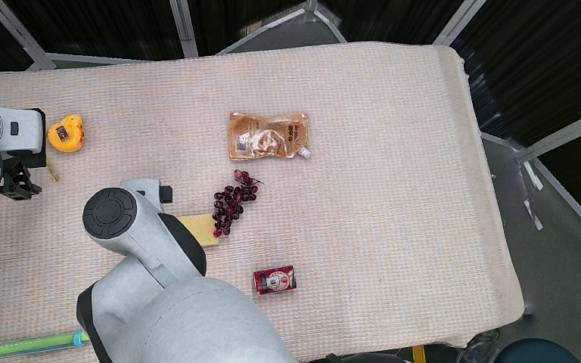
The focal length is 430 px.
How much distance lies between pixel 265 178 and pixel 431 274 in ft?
1.423

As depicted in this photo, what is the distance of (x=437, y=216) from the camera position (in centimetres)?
99.6

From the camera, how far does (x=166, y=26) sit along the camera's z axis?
1.477 metres

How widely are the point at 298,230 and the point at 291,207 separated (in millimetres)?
54

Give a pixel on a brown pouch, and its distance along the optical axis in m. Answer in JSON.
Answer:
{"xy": [290, 131], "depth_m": 0.991}

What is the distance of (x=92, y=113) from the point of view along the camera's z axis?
981 mm

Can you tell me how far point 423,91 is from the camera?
1.073 m

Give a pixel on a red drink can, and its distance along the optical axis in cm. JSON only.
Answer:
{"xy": [266, 280], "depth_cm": 87.4}

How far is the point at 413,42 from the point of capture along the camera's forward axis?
4.777ft

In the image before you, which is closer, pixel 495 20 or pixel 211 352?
pixel 211 352

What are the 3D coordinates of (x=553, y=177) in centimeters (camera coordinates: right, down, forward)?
(106.7, -1.7, 173.8)

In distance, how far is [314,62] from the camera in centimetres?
106.5

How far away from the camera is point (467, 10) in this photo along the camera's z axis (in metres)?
1.177

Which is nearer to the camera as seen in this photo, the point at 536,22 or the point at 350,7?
the point at 536,22

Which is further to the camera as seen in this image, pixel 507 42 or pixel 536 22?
pixel 507 42

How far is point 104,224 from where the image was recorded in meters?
0.529

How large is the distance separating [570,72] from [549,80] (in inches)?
2.71

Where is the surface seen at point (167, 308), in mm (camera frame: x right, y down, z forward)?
(-100, 104, 348)

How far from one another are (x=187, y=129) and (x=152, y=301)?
0.647 m
